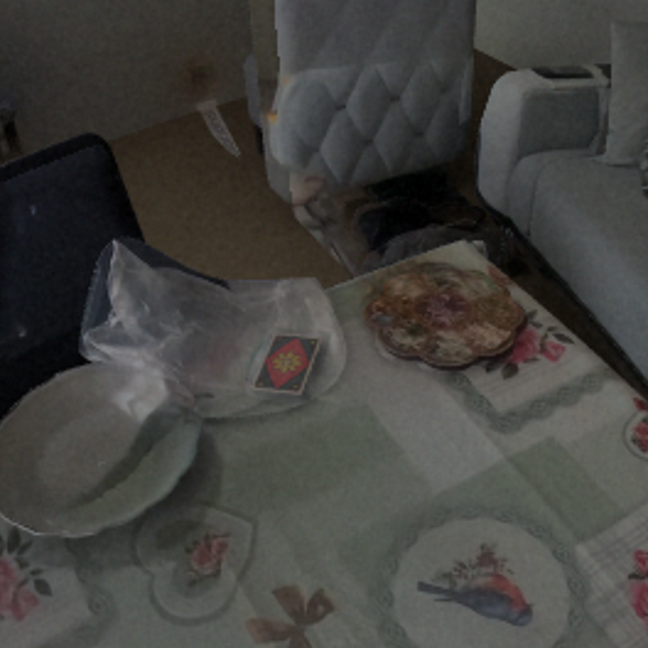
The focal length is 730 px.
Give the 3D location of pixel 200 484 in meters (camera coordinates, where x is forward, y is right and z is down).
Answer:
(0.654, -0.116, 0.145)

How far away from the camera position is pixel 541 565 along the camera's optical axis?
0.555 meters

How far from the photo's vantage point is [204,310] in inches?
30.03

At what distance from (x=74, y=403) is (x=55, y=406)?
0.069ft

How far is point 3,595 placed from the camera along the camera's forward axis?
1.905 feet

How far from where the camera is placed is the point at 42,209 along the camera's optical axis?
934mm

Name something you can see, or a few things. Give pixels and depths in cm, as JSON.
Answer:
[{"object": "patterned flower shaped trivet", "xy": [487, 327], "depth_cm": 77.6}, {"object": "plastic bag", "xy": [177, 317], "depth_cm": 73.3}]

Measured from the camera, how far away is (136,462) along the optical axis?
2.222 feet

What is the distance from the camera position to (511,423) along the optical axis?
0.677 m

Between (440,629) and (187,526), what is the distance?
9.51 inches

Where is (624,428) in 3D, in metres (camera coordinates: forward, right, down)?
(0.661, 0.293, 0.095)

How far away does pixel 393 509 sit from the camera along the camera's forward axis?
0.613 metres

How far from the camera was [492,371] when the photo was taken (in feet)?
2.402
